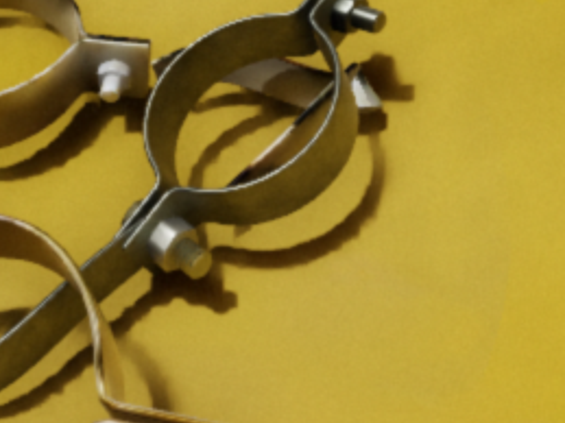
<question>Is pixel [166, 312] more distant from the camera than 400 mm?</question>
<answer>No</answer>
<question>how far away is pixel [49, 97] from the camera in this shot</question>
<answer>190 mm</answer>
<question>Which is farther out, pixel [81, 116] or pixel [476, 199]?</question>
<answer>Pixel [81, 116]</answer>
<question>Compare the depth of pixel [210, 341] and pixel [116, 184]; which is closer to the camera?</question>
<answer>Pixel [210, 341]</answer>
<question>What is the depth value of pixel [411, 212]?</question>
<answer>182 mm</answer>
